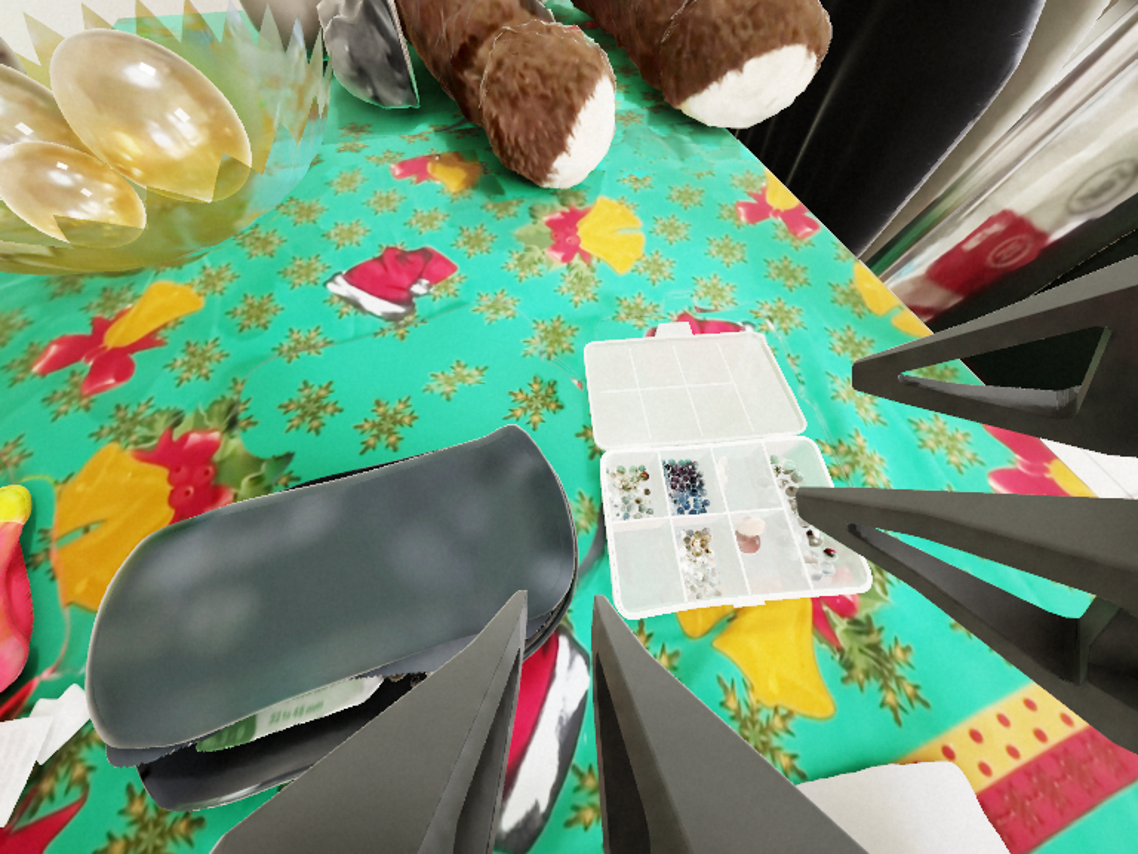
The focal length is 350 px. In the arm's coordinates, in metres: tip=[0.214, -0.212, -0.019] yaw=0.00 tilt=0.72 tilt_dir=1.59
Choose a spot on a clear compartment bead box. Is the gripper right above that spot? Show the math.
Clear compartment bead box: at (649, 396)
Spot straight below the gripper: (560, 607)
Error right in the image ≈ 0.054 m
Error up in the image ≈ 0.132 m
Image right, in the arm's axes = (cos(yaw), sin(yaw)) = (cos(0.00), sin(0.00)) = (1.000, 0.000)
Image up, in the arm's axes = (-sin(yaw), cos(yaw)) = (0.000, 1.000)
Move = error right * image right + error up * image up = 0.054 * (1.000, 0.000) + 0.132 * (0.000, 1.000) = (0.054, 0.132) m
Target = tip + move = (0.214, -0.212) + (0.054, 0.132) = (0.268, -0.080) m
Distance to move = sqrt(0.054^2 + 0.132^2) = 0.143 m
Lined up (within 0.02 m)? 0.143 >= 0.02, so no
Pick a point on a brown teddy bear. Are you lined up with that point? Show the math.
Brown teddy bear: at (563, 125)
Spot straight below the gripper: (560, 607)
Error right in the image ≈ -0.018 m
Error up in the image ≈ 0.379 m
Image right, in the arm's axes = (cos(yaw), sin(yaw)) = (cos(0.00), sin(0.00)) = (1.000, 0.000)
Image up, in the arm's axes = (-sin(yaw), cos(yaw)) = (0.000, 1.000)
Move = error right * image right + error up * image up = -0.018 * (1.000, 0.000) + 0.379 * (0.000, 1.000) = (-0.018, 0.379) m
Target = tip + move = (0.214, -0.212) + (-0.018, 0.379) = (0.196, 0.167) m
Distance to move = sqrt((-0.018)^2 + 0.379^2) = 0.379 m
Lined up (within 0.02 m)? 0.379 >= 0.02, so no
